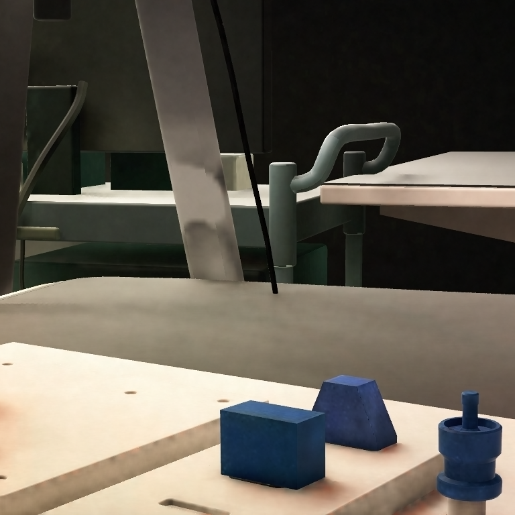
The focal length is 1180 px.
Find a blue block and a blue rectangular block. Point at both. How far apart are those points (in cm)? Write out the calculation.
Blue block: pixel (354, 399), depth: about 29.7 cm
Blue rectangular block: pixel (289, 456), depth: about 26.5 cm
Gap in the image plane: about 2.1 cm
Depth gap = 29.7 - 26.5 = 3.2 cm
Straight-line distance = sqrt(gap in the image plane^2 + depth gap^2) = sqrt(2.1^2 + 3.2^2) = 3.8 cm
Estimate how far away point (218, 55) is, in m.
1.509
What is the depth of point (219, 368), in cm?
45.8
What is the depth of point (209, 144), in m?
0.682
